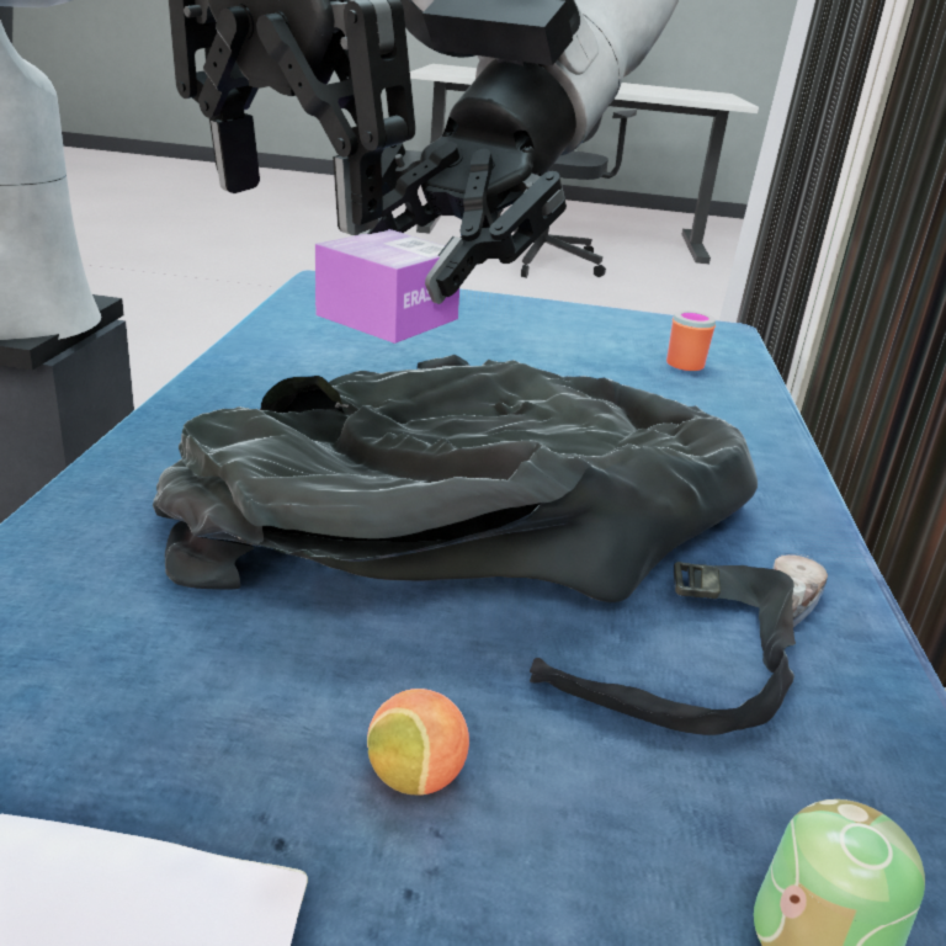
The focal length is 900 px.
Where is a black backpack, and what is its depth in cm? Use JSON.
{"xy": [585, 481], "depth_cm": 51.7}
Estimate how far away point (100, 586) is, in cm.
53.9
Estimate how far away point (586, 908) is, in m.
0.37
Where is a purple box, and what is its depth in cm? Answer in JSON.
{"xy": [347, 267], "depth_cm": 52.8}
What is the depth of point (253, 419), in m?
0.63
